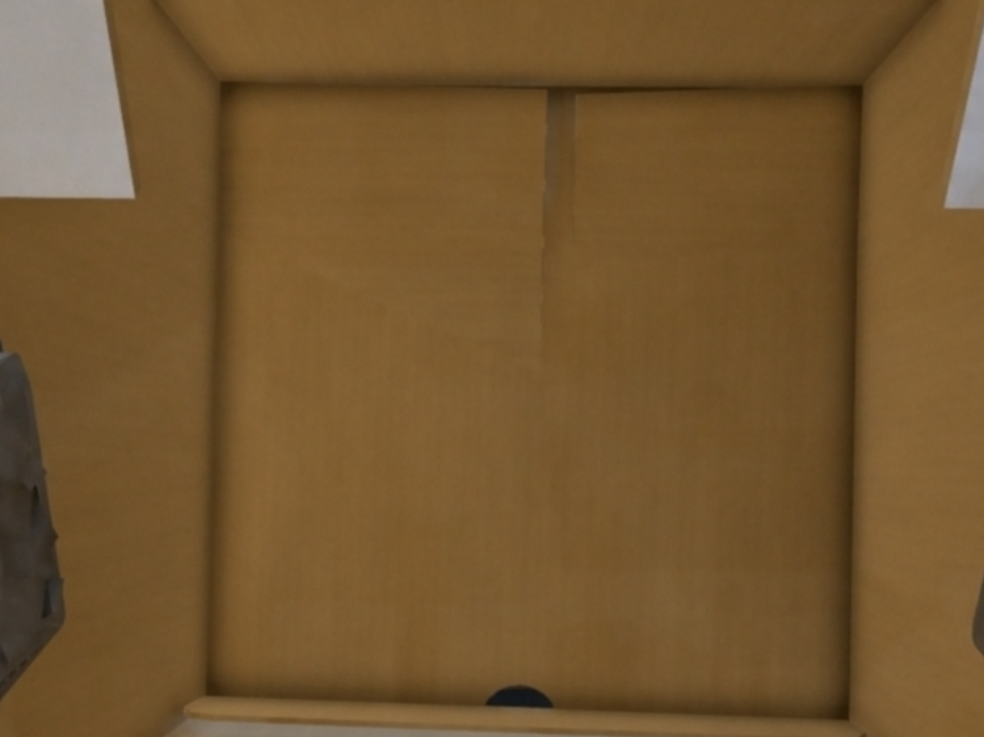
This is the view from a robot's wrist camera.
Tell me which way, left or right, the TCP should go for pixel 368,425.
Left
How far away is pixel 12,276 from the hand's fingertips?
124 mm
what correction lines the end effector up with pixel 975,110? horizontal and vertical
Right by 40 mm, then up by 30 mm
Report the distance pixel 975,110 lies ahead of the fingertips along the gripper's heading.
19 mm
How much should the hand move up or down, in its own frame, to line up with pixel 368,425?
Down by 54 mm
